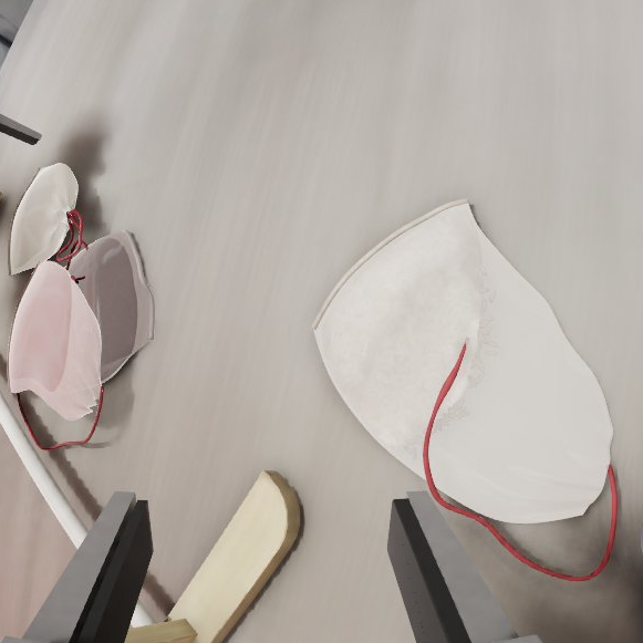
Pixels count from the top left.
Question: The white fabric pouch located at [456, 352] — depth? Round it.
Answer: around 0.22 m

Question: checking depth order, the wooden clothesline stand located at [213, 598] or the pink fabric pouch located at [47, 330] nearer the camera?
Answer: the wooden clothesline stand

Question: What is the depth value of the point at [136, 75]? Round it.
Answer: around 0.40 m

Question: Can you tell how far the point at [261, 444] is from the camera? Round it.
Answer: around 0.27 m

Question: Of the point at [82, 128] and the point at [348, 467], which is a longer way from the camera?
Answer: the point at [82, 128]

Question: What's the distance from my viewpoint to the point at [125, 629]? Round it.
Answer: around 0.07 m

Question: Along the viewing direction, how far away is the point at [353, 620]? Round it.
Answer: around 0.22 m

